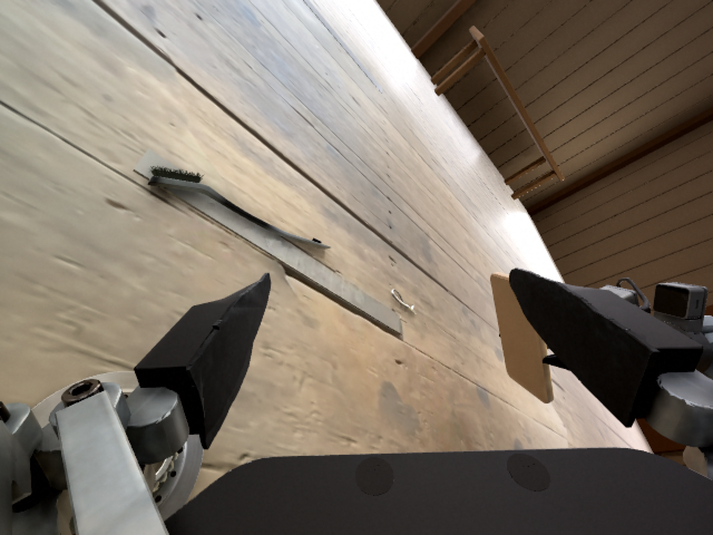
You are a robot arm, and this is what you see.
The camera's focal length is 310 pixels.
- Compare the depth of the surface at (x=121, y=402) and the surface at (x=188, y=461); which is closer to the camera? Tell me briefly.
- Should be the surface at (x=121, y=402).
- The surface at (x=612, y=353) and the surface at (x=184, y=183): how much farther off is the second one, in centimeters? Tell me briefly.
- It's 23.8 centimetres farther away.
- The surface at (x=607, y=333) is further than the surface at (x=645, y=502) by how much, in centimeters? Tell me briefly.
- My estimate is 3.6 centimetres.
- Let me check the distance from the surface at (x=645, y=502) to the surface at (x=188, y=461). Answer in centimeters. Tell me briefly.
- Roughly 26.2 centimetres.
- Is the surface at (x=187, y=458) more than 50 centimetres from where the picture was taken?
- no
- Any idea how far the surface at (x=612, y=353) is from the surface at (x=607, y=333), in centimeters? Tell me briefly.
- Best guess: 0.4 centimetres.
